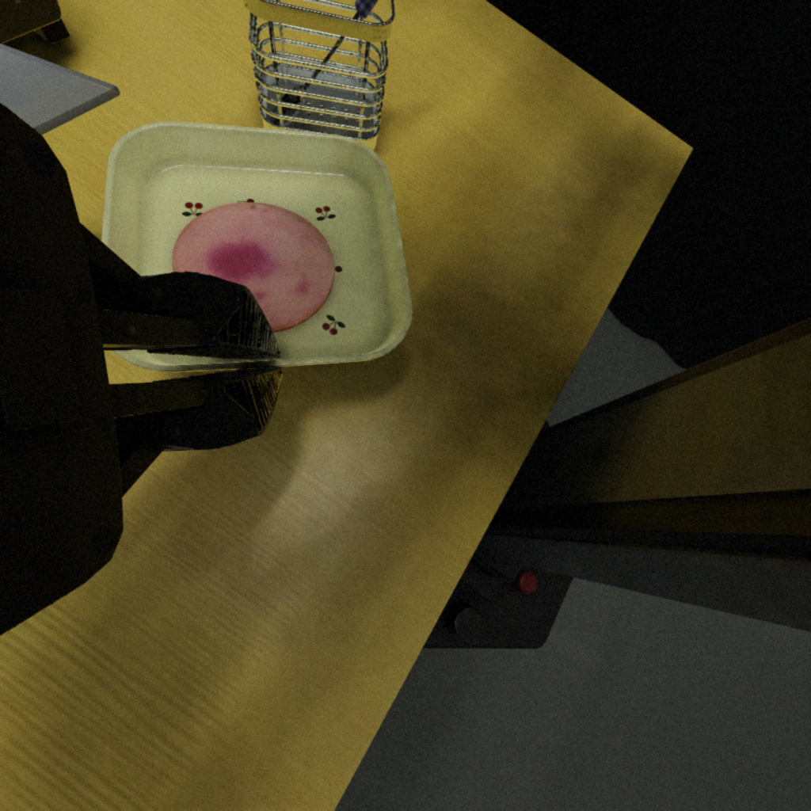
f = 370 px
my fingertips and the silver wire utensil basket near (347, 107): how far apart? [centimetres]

29.5 centimeters.

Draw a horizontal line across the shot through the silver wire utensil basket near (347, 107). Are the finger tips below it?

Yes.

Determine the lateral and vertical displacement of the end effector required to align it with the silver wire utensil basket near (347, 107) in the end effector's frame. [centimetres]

0.2 centimeters left, then 23.6 centimeters up.

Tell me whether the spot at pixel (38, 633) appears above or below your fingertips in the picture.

Below.

